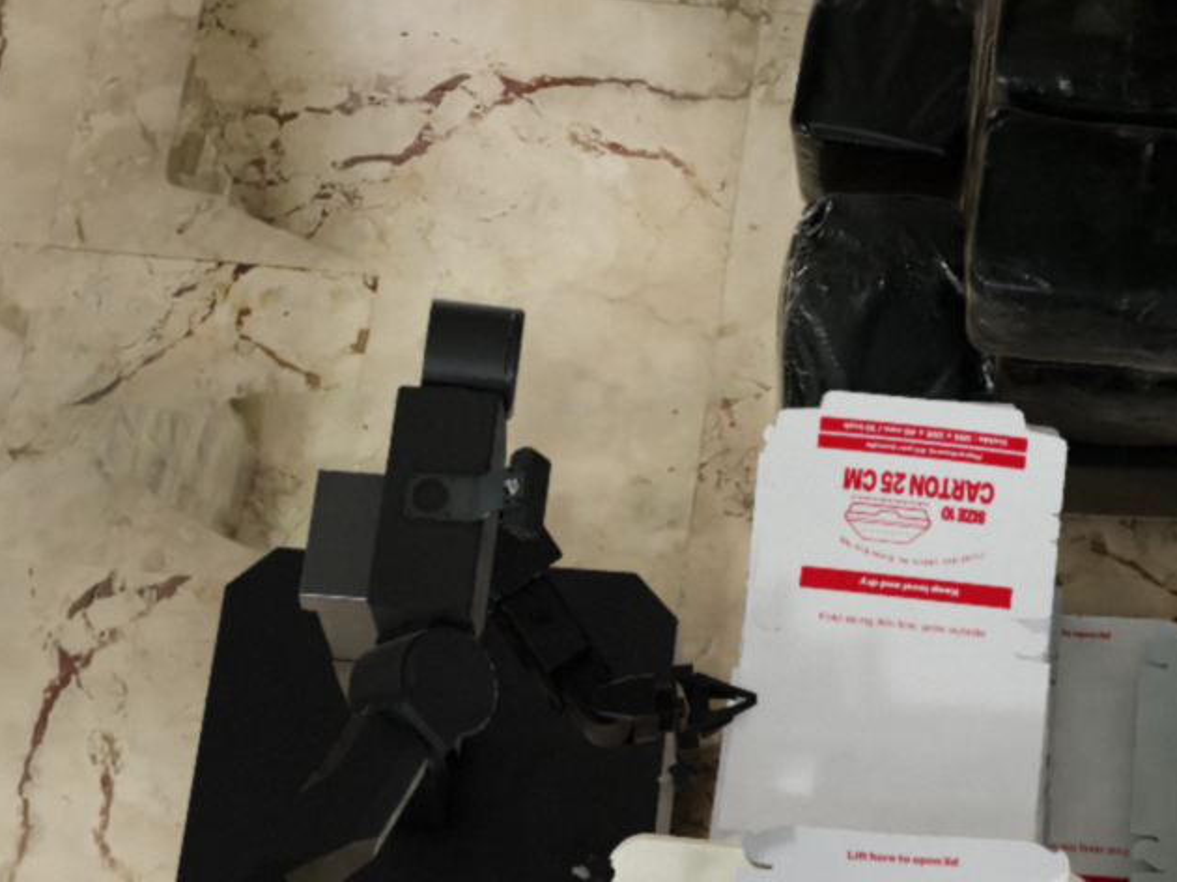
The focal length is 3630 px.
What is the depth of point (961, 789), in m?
4.230
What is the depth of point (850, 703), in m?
4.297
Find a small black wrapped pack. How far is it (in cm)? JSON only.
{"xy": [879, 51], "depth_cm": 515.9}
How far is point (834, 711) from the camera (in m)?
4.293
